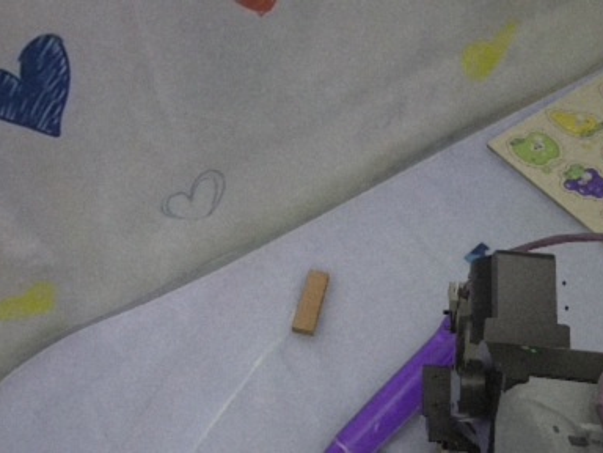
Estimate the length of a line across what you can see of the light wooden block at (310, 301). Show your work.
True span ~ 7.8 cm
Edge pixels: (301, 334), (319, 270)
Apparent span = sqrt((319 - 301)**2 + (334 - 270)**2) = 66 px
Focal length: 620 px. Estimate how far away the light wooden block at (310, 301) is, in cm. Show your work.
Depth = focal length * true span / apparent span = 620 * 7.8 / 66 = 73.3 cm
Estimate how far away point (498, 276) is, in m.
0.41
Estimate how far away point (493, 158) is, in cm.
77.7
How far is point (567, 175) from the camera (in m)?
0.74
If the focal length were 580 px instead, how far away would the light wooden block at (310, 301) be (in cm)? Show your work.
Depth = focal length * true span / apparent span = 580 * 7.8 / 66 = 68.5 cm
